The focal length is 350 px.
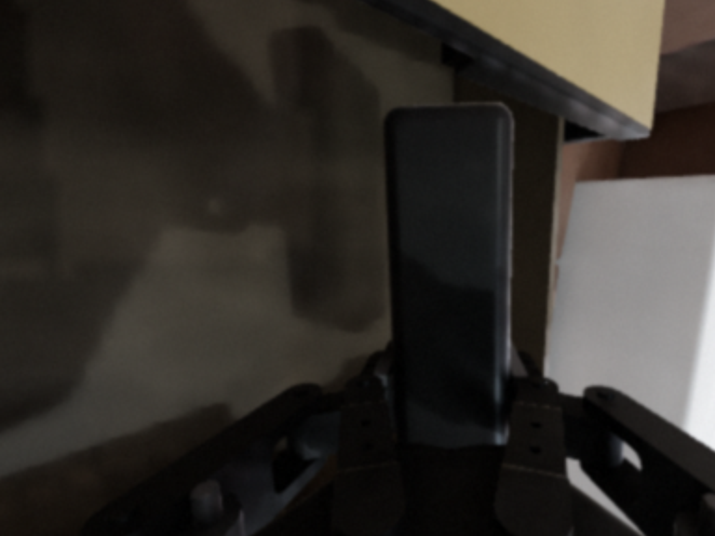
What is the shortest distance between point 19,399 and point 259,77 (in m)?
0.21

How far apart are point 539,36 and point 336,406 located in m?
0.16

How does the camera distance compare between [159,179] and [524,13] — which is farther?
[159,179]

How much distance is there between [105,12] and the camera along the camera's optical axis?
0.20 meters

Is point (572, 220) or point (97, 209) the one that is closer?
point (97, 209)

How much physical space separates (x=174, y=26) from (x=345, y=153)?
11.7 cm

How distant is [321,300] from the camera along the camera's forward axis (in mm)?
282

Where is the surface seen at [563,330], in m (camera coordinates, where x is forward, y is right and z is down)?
(0.466, 0.317, 0.092)

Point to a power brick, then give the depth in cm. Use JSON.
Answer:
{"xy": [432, 214], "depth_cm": 10.4}

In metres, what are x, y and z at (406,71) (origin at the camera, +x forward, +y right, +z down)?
(0.297, 0.052, -0.169)

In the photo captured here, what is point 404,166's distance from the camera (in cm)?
10.3

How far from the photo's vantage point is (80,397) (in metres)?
0.22

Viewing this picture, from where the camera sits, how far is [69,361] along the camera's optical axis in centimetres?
21.3

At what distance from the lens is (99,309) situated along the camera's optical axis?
8.50 inches

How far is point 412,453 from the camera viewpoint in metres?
0.08

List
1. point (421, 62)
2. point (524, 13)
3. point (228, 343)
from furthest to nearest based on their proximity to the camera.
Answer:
point (421, 62) > point (228, 343) > point (524, 13)

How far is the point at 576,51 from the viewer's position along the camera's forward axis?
150 millimetres

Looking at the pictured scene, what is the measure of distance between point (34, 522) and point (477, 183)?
0.874 ft
